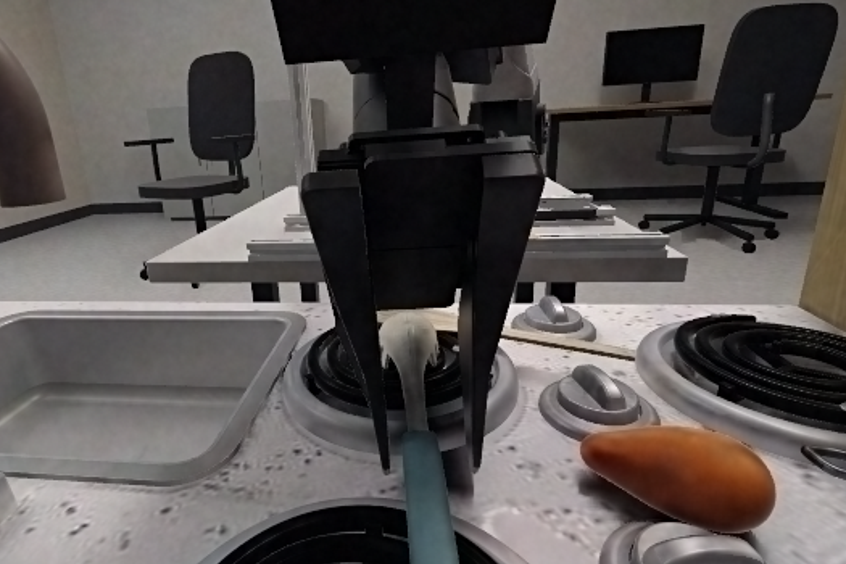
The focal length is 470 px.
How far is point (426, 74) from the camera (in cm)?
18.9
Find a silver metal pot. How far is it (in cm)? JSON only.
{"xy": [829, 452], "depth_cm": 14.0}
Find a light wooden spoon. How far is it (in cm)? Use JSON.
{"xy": [600, 350], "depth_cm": 25.4}
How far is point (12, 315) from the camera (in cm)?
40.3
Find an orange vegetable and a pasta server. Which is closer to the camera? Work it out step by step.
Orange vegetable: at (738, 487), depth ≈ 15.3 cm
Pasta server: at (397, 342), depth ≈ 24.7 cm
Compare the depths: 15.3 < 24.7
Closer: orange vegetable
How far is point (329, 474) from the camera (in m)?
0.206
